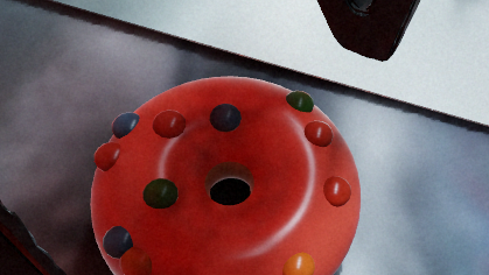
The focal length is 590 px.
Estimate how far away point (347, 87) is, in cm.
18.9
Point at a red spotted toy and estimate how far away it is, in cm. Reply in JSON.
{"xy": [161, 189], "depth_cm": 13.6}
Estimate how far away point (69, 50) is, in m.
0.18
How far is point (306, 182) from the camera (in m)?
0.14
